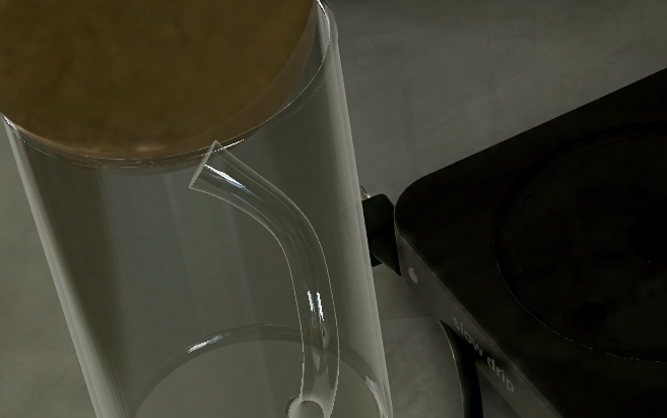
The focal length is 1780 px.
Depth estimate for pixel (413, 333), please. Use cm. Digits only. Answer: 73.9
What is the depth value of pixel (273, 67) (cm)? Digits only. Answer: 53.7
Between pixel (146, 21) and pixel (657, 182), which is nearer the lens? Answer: pixel (146, 21)
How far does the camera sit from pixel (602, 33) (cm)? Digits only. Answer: 87.4
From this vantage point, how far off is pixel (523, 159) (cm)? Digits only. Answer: 75.0
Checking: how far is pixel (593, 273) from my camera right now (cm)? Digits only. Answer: 69.9
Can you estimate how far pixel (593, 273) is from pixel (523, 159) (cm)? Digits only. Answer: 7.2
